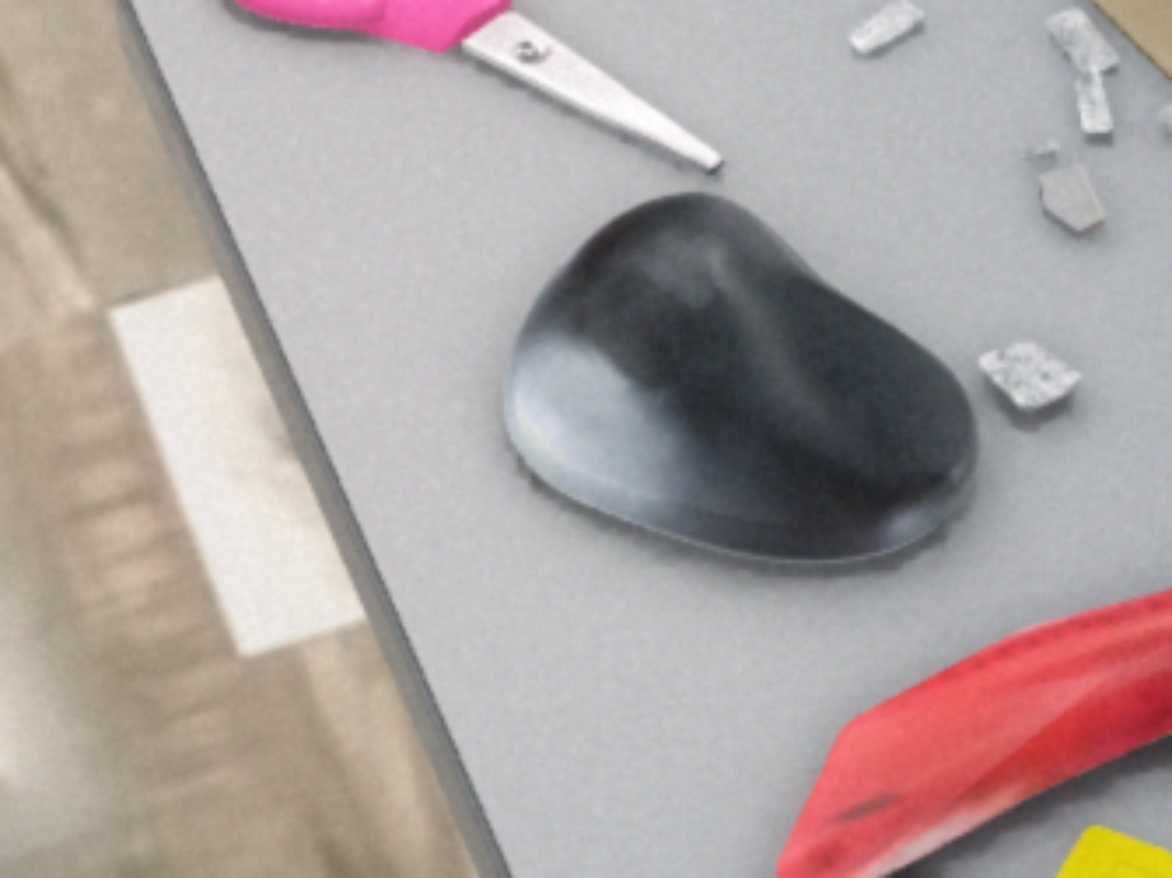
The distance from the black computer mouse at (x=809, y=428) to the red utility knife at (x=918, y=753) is 8 cm.
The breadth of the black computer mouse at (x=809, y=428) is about 7 cm.
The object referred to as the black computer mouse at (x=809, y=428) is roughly 10 cm long.
